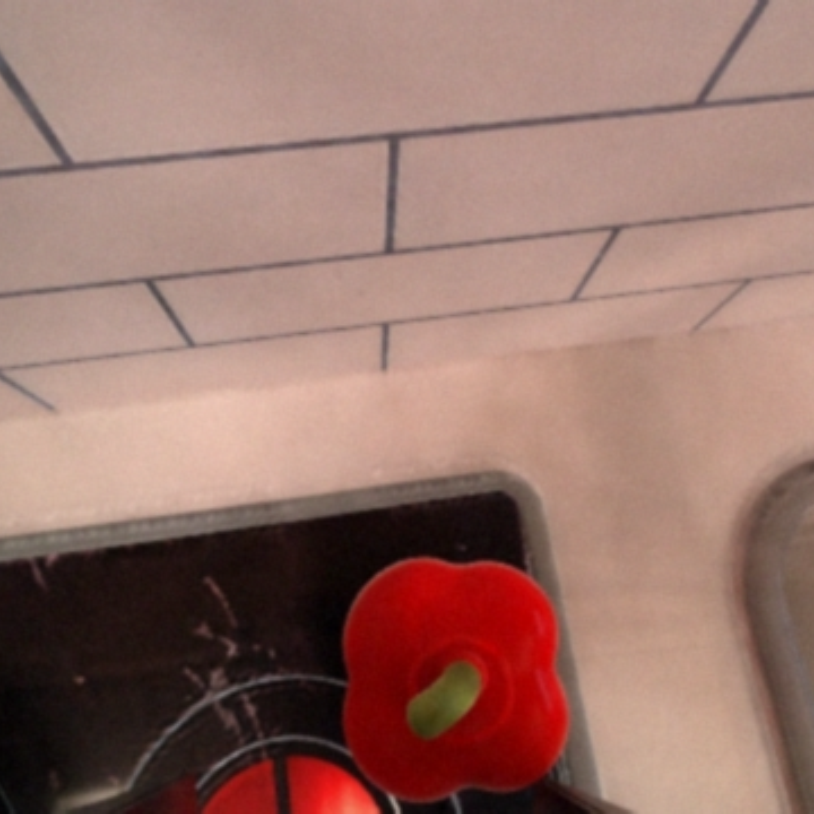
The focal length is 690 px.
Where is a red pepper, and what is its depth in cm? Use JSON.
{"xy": [451, 695], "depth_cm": 11.8}
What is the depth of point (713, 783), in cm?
18.6
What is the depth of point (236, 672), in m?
0.184
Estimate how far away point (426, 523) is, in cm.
19.8
